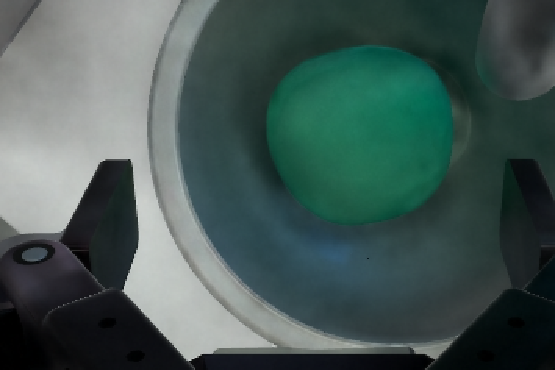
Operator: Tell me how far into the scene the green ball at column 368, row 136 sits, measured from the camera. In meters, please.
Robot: 0.315 meters
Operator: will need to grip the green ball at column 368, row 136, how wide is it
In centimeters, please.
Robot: 6.5 centimeters
